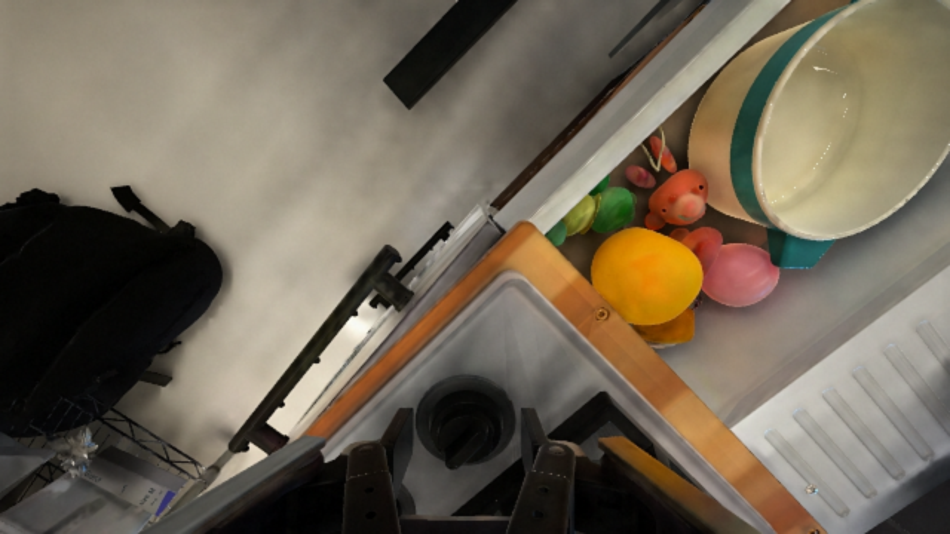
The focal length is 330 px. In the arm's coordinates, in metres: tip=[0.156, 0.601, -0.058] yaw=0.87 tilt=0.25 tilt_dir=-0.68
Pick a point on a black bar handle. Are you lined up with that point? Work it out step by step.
Black bar handle: pixel (405, 272)
Where the gripper would land: (466, 417)
Gap right in the picture ≈ -0.113 m
Gap up in the picture ≈ -0.026 m (as if seen from straight overhead; perspective puts the point's pixel above the landing spot)
Picture right, in the arm's axes = (cos(yaw), sin(yaw)) = (cos(0.87), sin(0.87)) = (0.645, 0.764)
Picture up, in the arm's axes = (-sin(yaw), cos(yaw)) = (-0.764, 0.645)
Move = gap right · picture right + gap up · picture up = -0.113 · (0.645, 0.764) + (-0.026) · (-0.764, 0.645) = (-0.053, -0.103) m
Target = tip + move = (0.156, 0.601) + (-0.053, -0.103) = (0.103, 0.498) m
Length of the move = √((-0.053)² + (-0.103)²) = 0.116 m
Lined up (within 0.02 m)? 0.116 ≥ 0.02, so no
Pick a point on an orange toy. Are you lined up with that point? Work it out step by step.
Orange toy: pixel (685, 198)
Where the gripper would land: (466, 417)
Gap right in the picture ≈ 0.134 m
Gap up in the picture ≈ 0.103 m
Picture right, in the arm's axes = (cos(yaw), sin(yaw)) = (cos(0.87), sin(0.87)) = (0.645, 0.764)
Picture up, in the arm's axes = (-sin(yaw), cos(yaw)) = (-0.764, 0.645)
Move = gap right · picture right + gap up · picture up = 0.134 · (0.645, 0.764) + 0.103 · (-0.764, 0.645) = (0.008, 0.169) m
Target = tip + move = (0.156, 0.601) + (0.008, 0.169) = (0.164, 0.770) m
Length of the move = √(0.008² + 0.169²) = 0.169 m
Lined up (within 0.02 m)? 0.169 ≥ 0.02, so no
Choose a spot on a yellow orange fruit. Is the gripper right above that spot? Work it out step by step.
Yellow orange fruit: pixel (650, 295)
Where the gripper would land: (466, 417)
Gap right in the picture ≈ 0.103 m
Gap up in the picture ≈ 0.050 m
Picture right, in the arm's axes = (cos(yaw), sin(yaw)) = (cos(0.87), sin(0.87)) = (0.645, 0.764)
Picture up, in the arm's axes = (-sin(yaw), cos(yaw)) = (-0.764, 0.645)
Move = gap right · picture right + gap up · picture up = 0.103 · (0.645, 0.764) + 0.050 · (-0.764, 0.645) = (0.028, 0.111) m
Target = tip + move = (0.156, 0.601) + (0.028, 0.111) = (0.184, 0.712) m
Length of the move = √(0.028² + 0.111²) = 0.114 m
Lined up (within 0.02 m)? 0.114 ≥ 0.02, so no
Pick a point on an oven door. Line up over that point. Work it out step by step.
Oven door: pixel (261, 433)
Where the gripper would land: (466, 417)
Gap right in the picture ≈ -0.157 m
Gap up in the picture ≈ -0.071 m
Picture right, in the arm's axes = (cos(yaw), sin(yaw)) = (cos(0.87), sin(0.87)) = (0.645, 0.764)
Picture up, in the arm's axes = (-sin(yaw), cos(yaw)) = (-0.764, 0.645)
Move = gap right · picture right + gap up · picture up = -0.157 · (0.645, 0.764) + (-0.071) · (-0.764, 0.645) = (-0.047, -0.166) m
Target = tip + move = (0.156, 0.601) + (-0.047, -0.166) = (0.109, 0.435) m
Length of the move = √((-0.047)² + (-0.166)²) = 0.173 m
Lined up already (within 0.02 m)? 0.173 ≥ 0.02, so no
